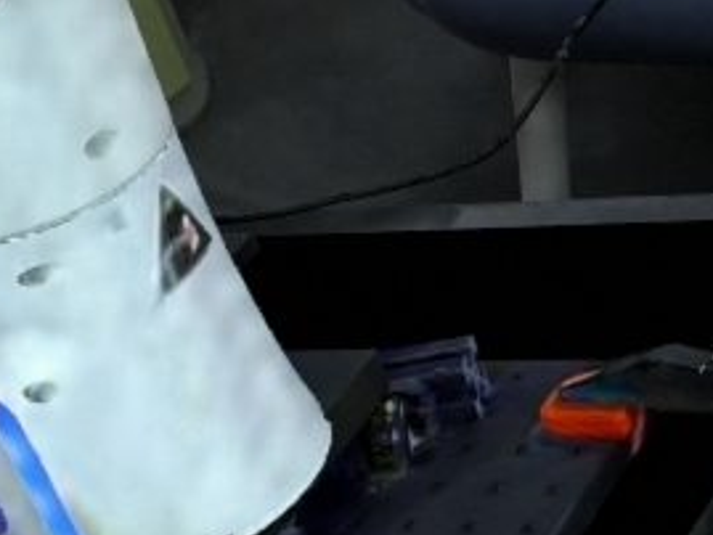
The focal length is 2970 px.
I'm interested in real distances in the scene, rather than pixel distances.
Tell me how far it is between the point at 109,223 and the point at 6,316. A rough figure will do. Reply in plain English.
Roughly 2 inches in a straight line.
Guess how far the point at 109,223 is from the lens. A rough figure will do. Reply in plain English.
The point at 109,223 sits about 41 inches away.
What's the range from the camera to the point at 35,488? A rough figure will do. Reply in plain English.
Looks like 42 inches.
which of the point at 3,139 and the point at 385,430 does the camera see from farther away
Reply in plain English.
The point at 385,430, it's more distant.
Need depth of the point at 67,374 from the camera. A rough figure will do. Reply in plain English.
41 inches or so.
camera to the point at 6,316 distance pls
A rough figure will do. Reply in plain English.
41 inches or so.
